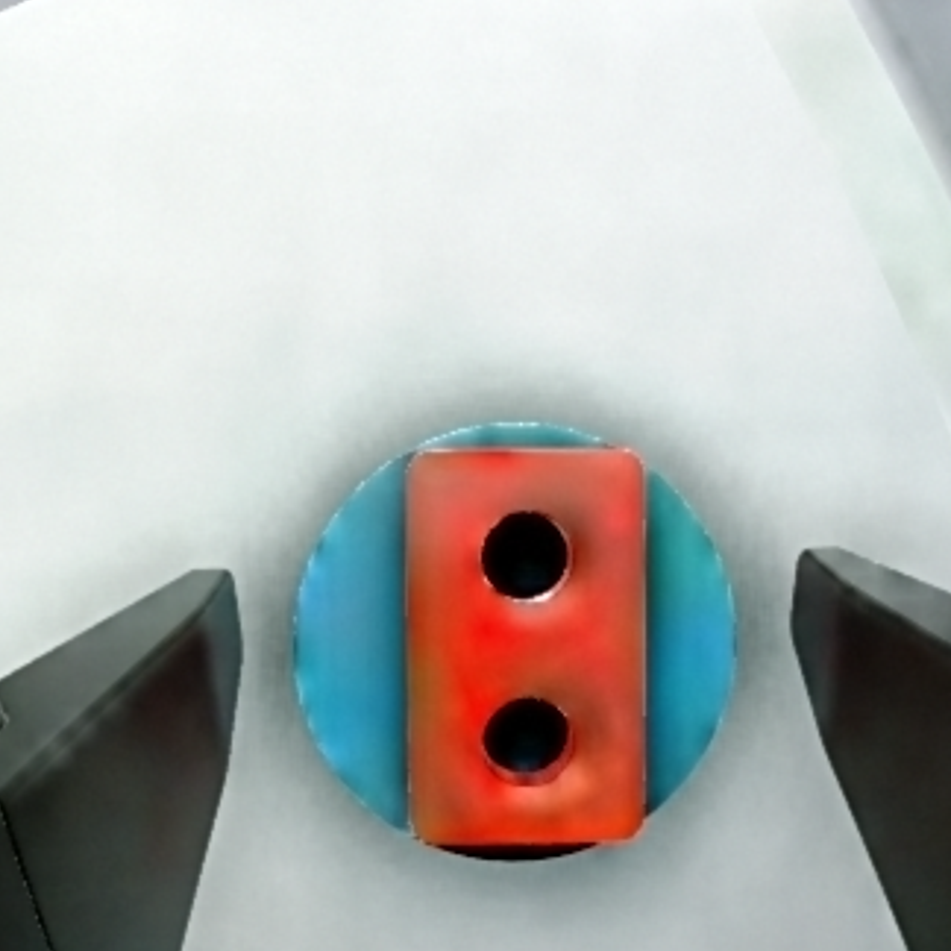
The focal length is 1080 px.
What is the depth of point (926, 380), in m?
0.140
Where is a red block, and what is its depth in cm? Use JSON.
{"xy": [606, 641], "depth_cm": 11.6}
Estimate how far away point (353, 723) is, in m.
0.122
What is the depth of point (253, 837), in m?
0.134
